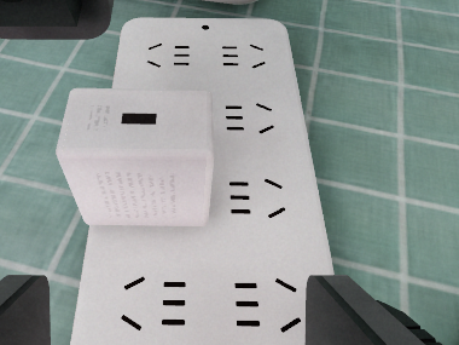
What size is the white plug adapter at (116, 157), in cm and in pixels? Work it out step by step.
Physical span ≈ 4.6 cm
Opposite edges: (56, 157), (213, 157)
Apparent span = 213 − 56 = 157 px
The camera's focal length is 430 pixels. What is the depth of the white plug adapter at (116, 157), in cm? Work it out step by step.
Distance = focal length × physical span ÷ apparent span = 430 × 4.6 ÷ 157 = 12.6 cm
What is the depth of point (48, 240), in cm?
18.9
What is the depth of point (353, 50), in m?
0.264
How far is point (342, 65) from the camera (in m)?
0.255
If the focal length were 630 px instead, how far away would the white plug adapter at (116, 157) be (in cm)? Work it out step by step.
Distance = focal length × physical span ÷ apparent span = 630 × 4.6 ÷ 157 = 18.5 cm
